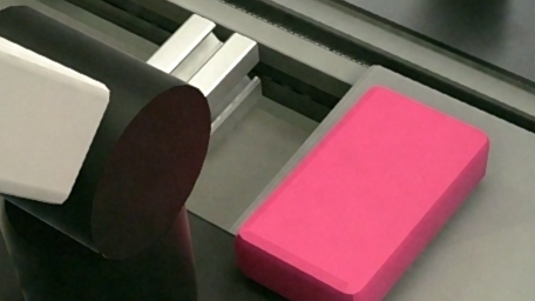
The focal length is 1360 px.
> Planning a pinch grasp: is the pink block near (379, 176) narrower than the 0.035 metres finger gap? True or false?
false
